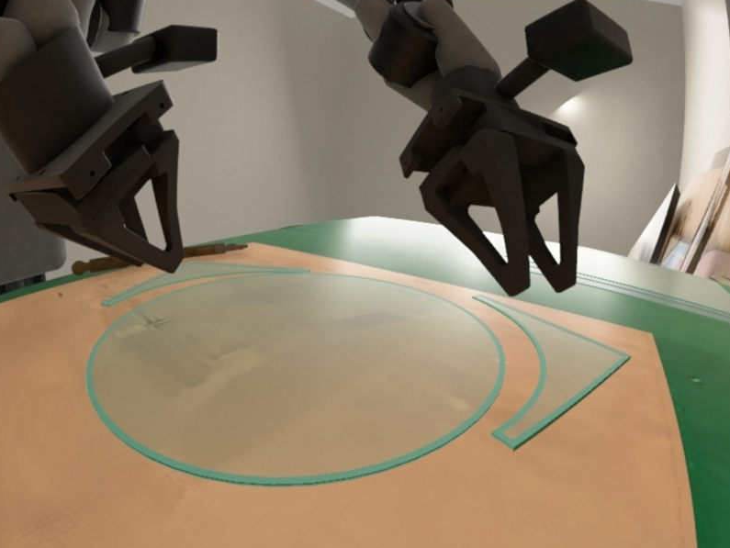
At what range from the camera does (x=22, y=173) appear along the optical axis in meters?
0.12

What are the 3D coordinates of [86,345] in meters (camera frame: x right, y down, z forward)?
(-0.124, 0.028, 0.129)

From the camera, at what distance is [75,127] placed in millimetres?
116

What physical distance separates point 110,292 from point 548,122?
29.0 centimetres

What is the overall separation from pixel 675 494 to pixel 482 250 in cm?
14.6

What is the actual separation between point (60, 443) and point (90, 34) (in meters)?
0.55

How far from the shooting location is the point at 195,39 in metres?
0.17

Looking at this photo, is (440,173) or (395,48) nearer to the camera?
(440,173)

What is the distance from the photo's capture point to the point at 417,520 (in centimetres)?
6.6

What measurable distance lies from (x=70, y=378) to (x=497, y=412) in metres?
0.15

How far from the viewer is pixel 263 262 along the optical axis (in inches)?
11.01

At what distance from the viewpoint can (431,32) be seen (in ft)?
0.68

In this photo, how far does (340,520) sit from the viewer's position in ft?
0.21

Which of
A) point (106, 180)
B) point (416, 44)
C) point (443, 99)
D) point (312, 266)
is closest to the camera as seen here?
point (106, 180)

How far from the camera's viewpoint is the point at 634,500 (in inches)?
2.42

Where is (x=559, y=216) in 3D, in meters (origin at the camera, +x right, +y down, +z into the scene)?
(0.108, -0.034, 0.186)

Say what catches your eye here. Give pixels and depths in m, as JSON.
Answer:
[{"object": "clear glass disc", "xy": [394, 365], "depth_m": 0.129}, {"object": "clear glass offcut", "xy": [188, 273], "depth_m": 0.235}]
